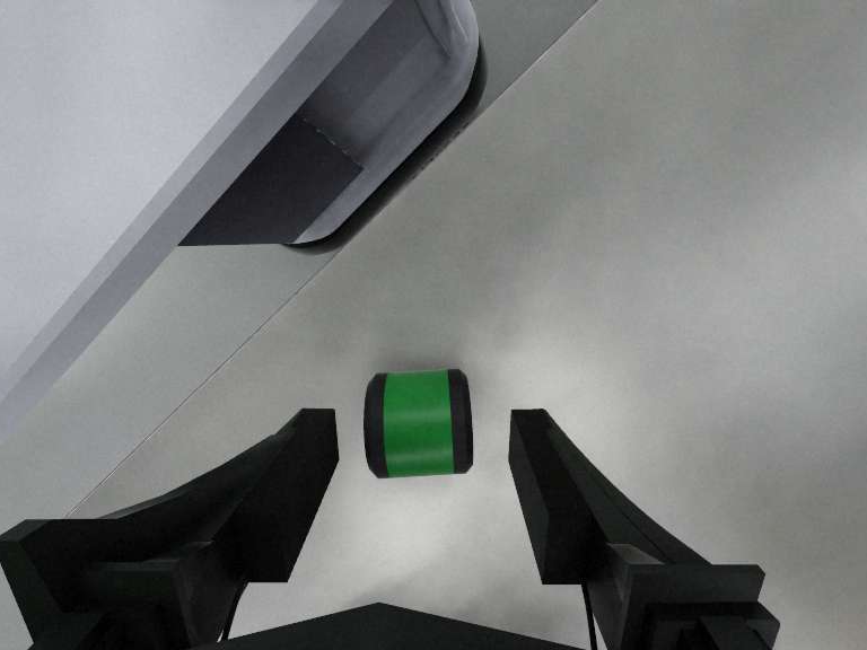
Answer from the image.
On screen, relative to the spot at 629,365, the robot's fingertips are lower.
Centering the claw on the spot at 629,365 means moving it 3 in right and 0 in up.
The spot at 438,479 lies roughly 2 in from the fingertips.
